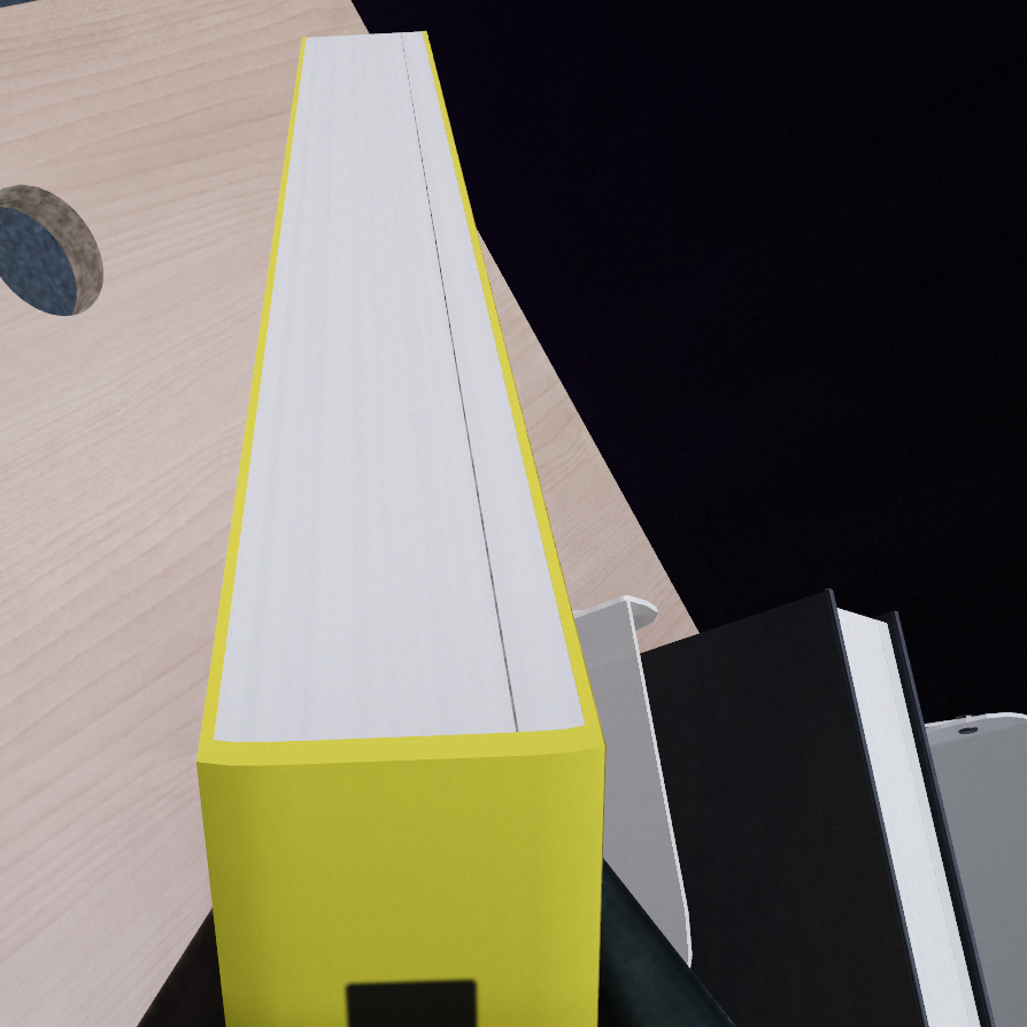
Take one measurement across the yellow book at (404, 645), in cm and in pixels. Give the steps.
Real span ~ 1.4 cm
Endpoints: (213, 645), (580, 645)
Apparent span = 580 - 213 = 367 px
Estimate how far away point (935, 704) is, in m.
1.499
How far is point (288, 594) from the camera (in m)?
0.067
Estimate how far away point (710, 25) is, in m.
1.401
